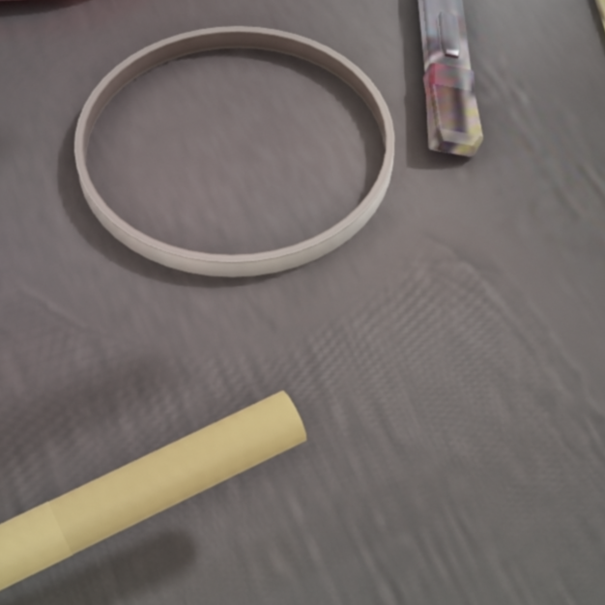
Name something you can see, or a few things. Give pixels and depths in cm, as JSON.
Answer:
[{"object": "thin white ring", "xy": [315, 56], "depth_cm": 35.0}, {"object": "craft knife", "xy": [442, 61], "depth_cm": 34.3}]

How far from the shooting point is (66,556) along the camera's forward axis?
0.236m

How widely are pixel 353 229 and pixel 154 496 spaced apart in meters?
0.102

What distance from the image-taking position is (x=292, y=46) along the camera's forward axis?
1.154ft

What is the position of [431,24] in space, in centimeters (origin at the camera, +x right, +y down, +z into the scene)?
(3.6, -7.7, 35.1)

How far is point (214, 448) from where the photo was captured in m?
0.241

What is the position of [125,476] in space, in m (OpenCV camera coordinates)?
(-0.034, 0.033, 0.238)

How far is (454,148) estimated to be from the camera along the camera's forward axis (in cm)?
32.9

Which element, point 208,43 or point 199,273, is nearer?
point 199,273

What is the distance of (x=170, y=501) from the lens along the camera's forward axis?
240mm

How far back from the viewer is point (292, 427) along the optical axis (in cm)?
24.5

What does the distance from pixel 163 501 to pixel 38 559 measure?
0.083 feet

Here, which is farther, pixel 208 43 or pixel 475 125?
pixel 208 43

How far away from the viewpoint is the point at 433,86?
33.7 centimetres

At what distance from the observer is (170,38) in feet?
1.145

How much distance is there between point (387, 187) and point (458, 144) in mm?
22

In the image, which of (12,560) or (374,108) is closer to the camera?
(12,560)

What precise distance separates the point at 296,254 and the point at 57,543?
0.335ft
